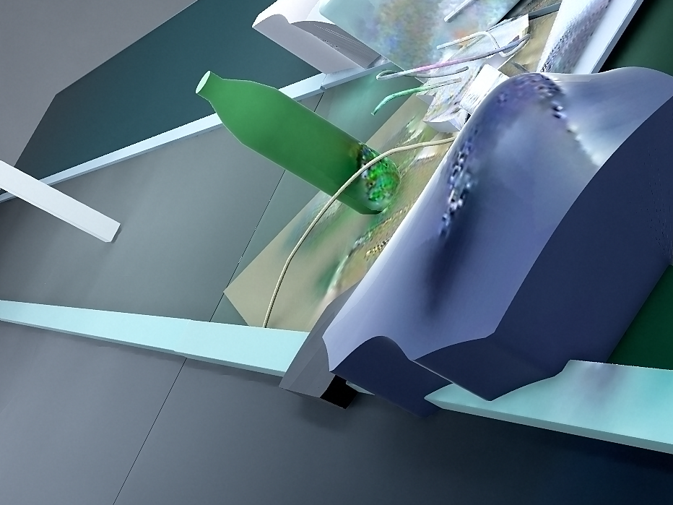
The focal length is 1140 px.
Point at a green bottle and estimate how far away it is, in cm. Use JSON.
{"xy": [334, 149], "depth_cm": 115.8}
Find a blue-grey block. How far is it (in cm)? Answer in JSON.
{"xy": [526, 214], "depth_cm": 75.2}
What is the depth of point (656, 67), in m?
0.914
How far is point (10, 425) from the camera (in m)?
2.080
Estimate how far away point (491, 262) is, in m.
0.758
